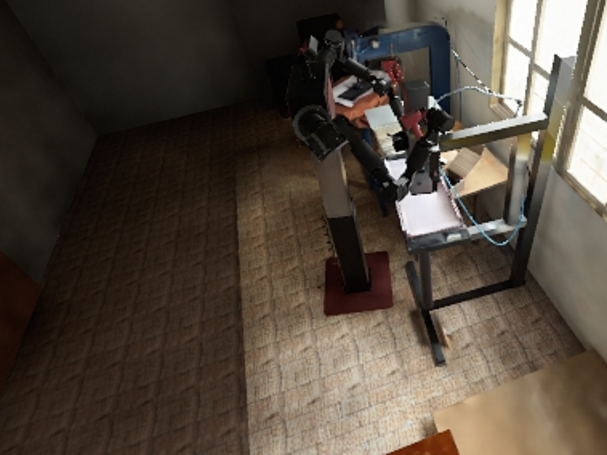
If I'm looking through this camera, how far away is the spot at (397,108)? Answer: 7.3 feet
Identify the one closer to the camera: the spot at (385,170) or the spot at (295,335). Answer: the spot at (385,170)
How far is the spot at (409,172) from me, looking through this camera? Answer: 5.1 feet
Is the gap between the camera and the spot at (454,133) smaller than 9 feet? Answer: yes
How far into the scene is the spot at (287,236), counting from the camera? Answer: 11.5 feet
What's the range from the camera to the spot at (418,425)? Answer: 7.7 feet
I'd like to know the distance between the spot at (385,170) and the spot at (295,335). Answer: 5.5 feet
